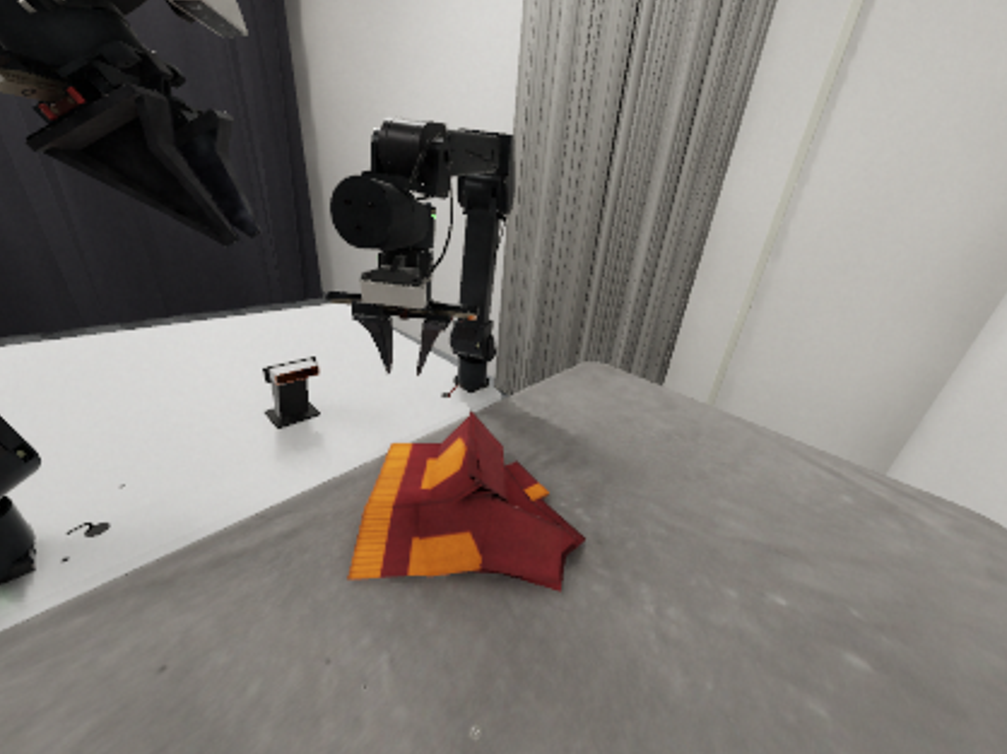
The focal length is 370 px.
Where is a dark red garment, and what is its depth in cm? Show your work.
Pixel: (430, 485)
Edges: (465, 570), (474, 412)
Size in the image = √((474 - 465)² + (570 - 412)²) = 158 px
Physical size ≈ 21.4 cm
Depth = focal length × physical size / size in the image = 370 × 21.4 / 158 = 50.1 cm
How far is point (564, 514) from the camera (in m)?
0.492
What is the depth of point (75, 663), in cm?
29.8
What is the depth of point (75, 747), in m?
0.256
